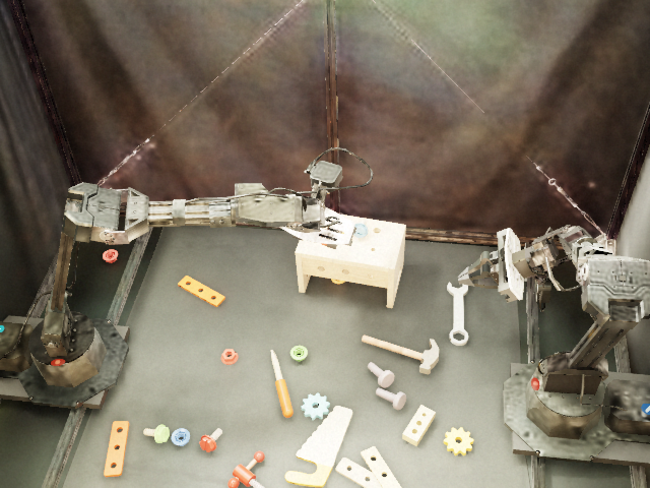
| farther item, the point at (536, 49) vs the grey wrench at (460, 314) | the grey wrench at (460, 314) |
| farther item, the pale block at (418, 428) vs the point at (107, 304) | the point at (107, 304) |
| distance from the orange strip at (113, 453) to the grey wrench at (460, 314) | 2.4ft |
